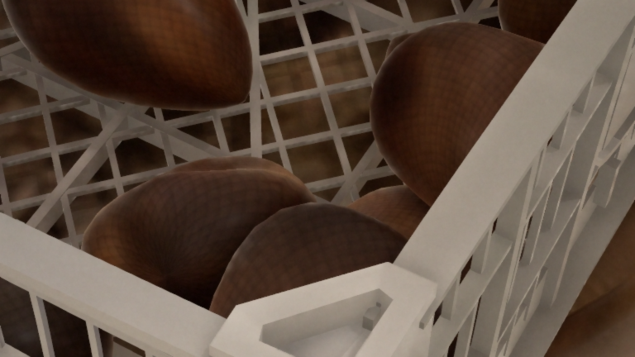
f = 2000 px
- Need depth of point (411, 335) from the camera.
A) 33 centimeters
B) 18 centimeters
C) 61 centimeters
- A
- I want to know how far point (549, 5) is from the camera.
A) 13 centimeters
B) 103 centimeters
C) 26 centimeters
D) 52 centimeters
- D
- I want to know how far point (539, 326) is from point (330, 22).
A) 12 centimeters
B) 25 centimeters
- A
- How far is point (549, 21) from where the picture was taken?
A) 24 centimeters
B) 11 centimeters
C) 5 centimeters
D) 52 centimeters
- D
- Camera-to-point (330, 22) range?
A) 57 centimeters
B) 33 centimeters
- A
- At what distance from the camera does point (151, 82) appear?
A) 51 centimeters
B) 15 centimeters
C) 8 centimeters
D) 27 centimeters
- A
